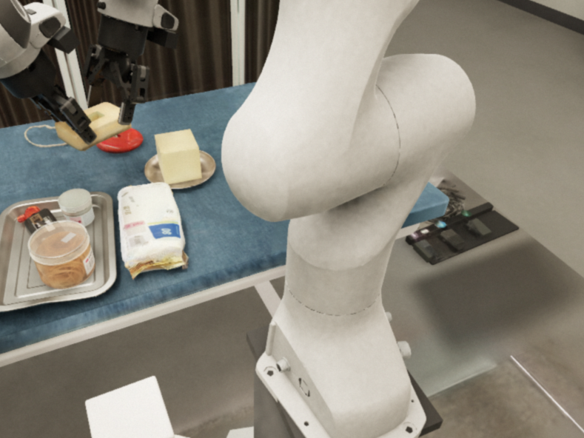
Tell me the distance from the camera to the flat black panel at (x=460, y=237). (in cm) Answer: 200.5 centimeters
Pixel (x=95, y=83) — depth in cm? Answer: 85.8 centimeters
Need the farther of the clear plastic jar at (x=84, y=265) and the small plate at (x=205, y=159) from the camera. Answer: the small plate
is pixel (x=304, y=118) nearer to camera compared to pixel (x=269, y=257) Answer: yes
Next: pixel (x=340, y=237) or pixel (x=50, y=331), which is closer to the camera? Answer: pixel (x=340, y=237)
